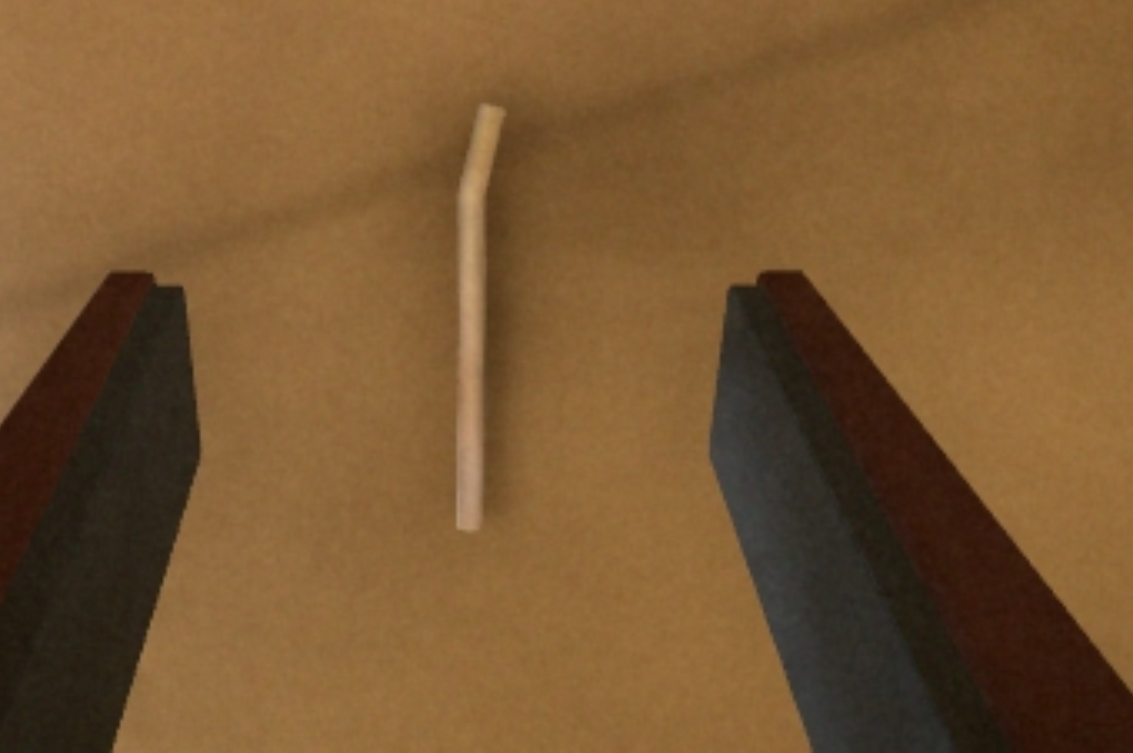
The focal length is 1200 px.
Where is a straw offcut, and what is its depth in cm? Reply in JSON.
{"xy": [484, 148], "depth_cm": 14.4}
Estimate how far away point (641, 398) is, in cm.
15.6
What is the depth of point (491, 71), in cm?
14.5
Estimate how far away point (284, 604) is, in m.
0.16
